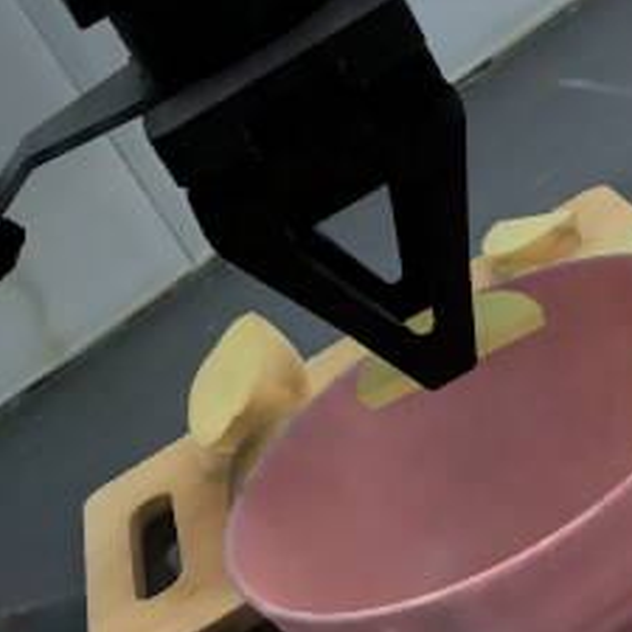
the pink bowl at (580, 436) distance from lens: 0.489 metres
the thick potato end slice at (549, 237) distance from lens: 0.638 metres
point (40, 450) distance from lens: 0.804 metres
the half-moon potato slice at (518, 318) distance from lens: 0.421 metres
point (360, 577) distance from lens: 0.475 metres
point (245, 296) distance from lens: 0.834 metres
